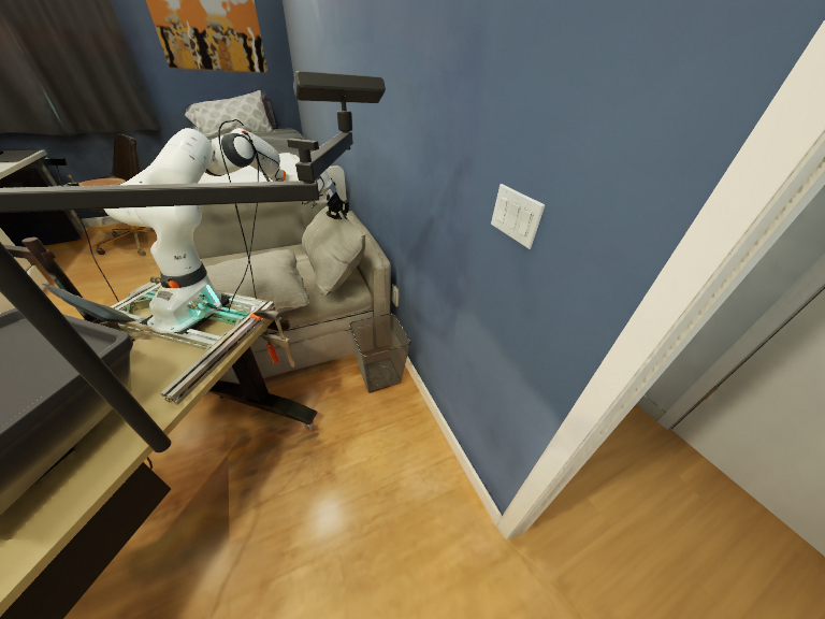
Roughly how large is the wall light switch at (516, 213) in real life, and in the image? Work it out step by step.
Real size ≈ 11.2 cm
Opposite edges: (506, 234), (525, 195)
Size in pixels = √((525 - 506)² + (234 - 195)²) = 43 px
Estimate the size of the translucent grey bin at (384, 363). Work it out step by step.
Real size ≈ 40.9 cm
Opposite edges: (376, 316), (392, 385)
Size in pixels = √((392 - 376)² + (385 - 316)²) = 71 px
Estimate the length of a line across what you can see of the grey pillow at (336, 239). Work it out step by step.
Real size ≈ 31.0 cm
Opposite edges: (312, 267), (352, 223)
Size in pixels = √((352 - 312)² + (267 - 223)²) = 59 px
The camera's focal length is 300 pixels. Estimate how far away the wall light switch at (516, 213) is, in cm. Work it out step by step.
Distance = focal length × real size / size in pixels = 300 × 11.2 / 43 = 78.1 cm
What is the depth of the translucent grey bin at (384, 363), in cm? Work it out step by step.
Distance = focal length × real size / size in pixels = 300 × 40.9 / 71 = 172.8 cm
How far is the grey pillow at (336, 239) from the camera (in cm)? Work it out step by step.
Distance = focal length × real size / size in pixels = 300 × 31.0 / 59 = 157.6 cm
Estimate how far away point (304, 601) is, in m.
1.04
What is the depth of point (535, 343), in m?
0.84
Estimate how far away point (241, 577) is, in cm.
107.5
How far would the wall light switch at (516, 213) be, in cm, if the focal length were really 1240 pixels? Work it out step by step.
Distance = focal length × real size / size in pixels = 1240 × 11.2 / 43 = 323.0 cm
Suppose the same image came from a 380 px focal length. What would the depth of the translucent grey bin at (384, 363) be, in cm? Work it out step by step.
Distance = focal length × real size / size in pixels = 380 × 40.9 / 71 = 218.9 cm
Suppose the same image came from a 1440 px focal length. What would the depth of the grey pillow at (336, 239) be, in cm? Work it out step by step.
Distance = focal length × real size / size in pixels = 1440 × 31.0 / 59 = 756.6 cm
